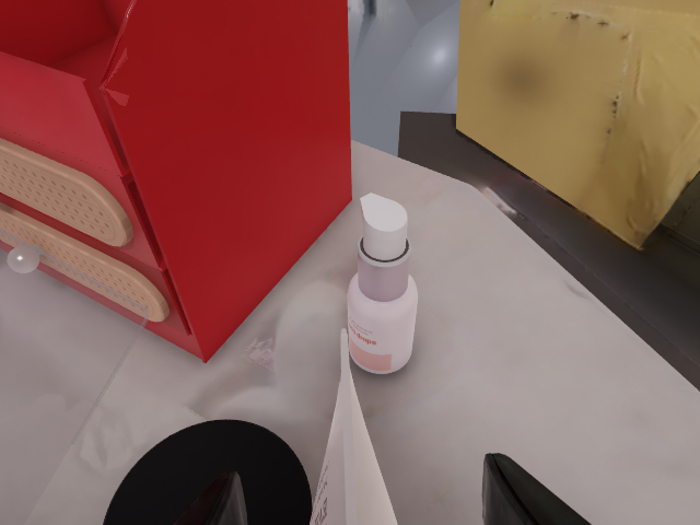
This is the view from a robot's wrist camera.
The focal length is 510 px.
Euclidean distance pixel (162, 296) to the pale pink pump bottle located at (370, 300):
10.8 cm
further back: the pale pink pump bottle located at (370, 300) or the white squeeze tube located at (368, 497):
the pale pink pump bottle
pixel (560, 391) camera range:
28.3 cm
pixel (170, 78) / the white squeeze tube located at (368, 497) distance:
17.5 cm
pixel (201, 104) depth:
22.3 cm
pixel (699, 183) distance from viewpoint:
51.2 cm
